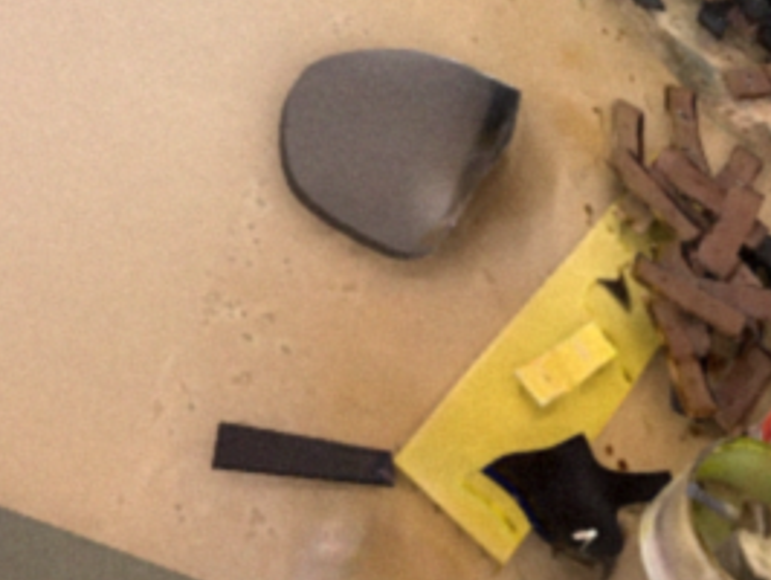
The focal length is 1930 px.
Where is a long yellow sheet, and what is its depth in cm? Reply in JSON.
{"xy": [589, 276], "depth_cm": 98.2}
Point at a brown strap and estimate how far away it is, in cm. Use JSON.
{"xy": [656, 201], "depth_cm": 102.1}
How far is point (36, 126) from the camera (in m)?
0.877
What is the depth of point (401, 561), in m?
0.820
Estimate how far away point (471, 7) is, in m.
1.080
